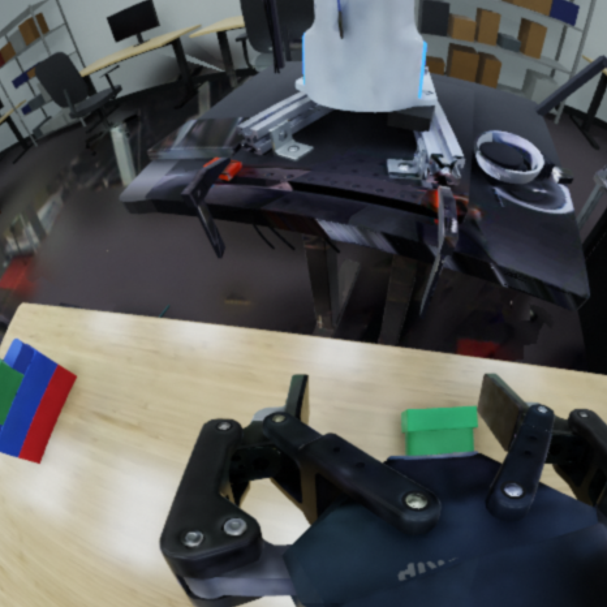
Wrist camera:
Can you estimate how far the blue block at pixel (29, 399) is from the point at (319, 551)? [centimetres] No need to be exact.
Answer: 39
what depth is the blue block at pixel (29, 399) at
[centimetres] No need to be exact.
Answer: 28
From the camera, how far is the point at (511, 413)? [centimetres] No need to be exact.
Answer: 11
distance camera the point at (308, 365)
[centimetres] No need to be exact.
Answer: 32
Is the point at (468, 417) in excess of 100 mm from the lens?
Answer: Yes.
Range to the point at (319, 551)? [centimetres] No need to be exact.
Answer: 6
